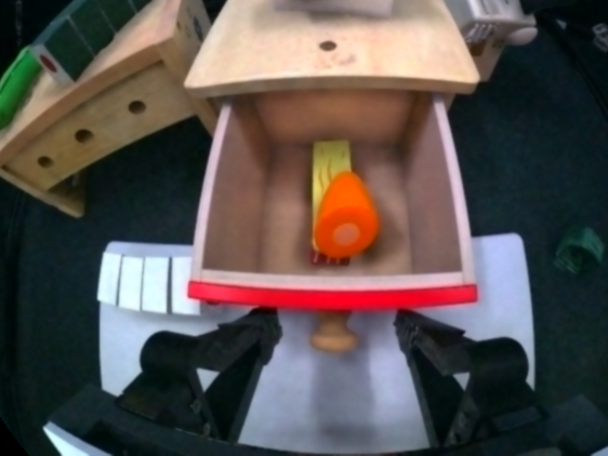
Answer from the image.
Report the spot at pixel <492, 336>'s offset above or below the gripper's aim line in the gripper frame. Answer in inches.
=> The gripper's vertical error to the spot at pixel <492, 336>, expressed in its own frame, is 1.5 in down.
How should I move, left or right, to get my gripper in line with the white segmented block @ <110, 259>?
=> That's left.
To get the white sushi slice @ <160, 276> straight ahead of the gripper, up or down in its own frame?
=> To aim directly at the white sushi slice @ <160, 276>, the end effector must shift, in its own frame, up.
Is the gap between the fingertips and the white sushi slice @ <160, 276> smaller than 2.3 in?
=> no
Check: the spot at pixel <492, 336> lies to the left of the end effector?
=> no
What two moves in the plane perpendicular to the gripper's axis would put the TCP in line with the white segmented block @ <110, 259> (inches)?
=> Aligning the claw with the white segmented block @ <110, 259> in the gripper's own frame takes 6.3 in to the left and 0.8 in up.
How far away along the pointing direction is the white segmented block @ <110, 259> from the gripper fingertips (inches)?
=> 0.3 in or so.
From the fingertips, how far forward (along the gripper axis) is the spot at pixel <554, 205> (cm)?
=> Roughly 7.3 cm.
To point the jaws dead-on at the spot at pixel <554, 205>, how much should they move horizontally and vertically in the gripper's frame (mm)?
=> To center the spot at pixel <554, 205> on the tool axis, the gripper moves 200 mm to the right and 54 mm up.
